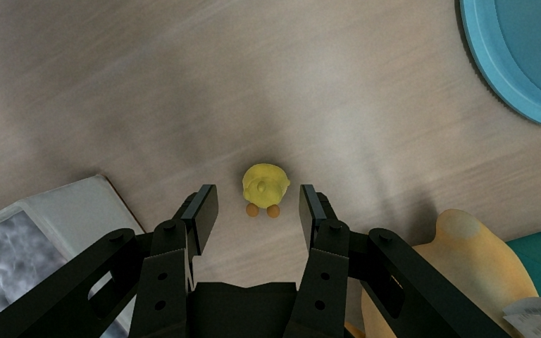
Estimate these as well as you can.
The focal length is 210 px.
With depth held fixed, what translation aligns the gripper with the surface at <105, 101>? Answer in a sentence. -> The horizontal and vertical correction to target the surface at <105, 101> is 116 millimeters left and 53 millimeters up.
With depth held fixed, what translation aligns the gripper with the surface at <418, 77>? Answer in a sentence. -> The horizontal and vertical correction to target the surface at <418, 77> is 112 millimeters right and 69 millimeters up.
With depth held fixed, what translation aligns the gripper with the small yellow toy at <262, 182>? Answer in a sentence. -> The horizontal and vertical correction to target the small yellow toy at <262, 182> is 2 millimeters right and 6 millimeters up.
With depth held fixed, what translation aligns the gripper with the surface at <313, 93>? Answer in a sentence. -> The horizontal and vertical correction to target the surface at <313, 93> is 39 millimeters right and 59 millimeters up.
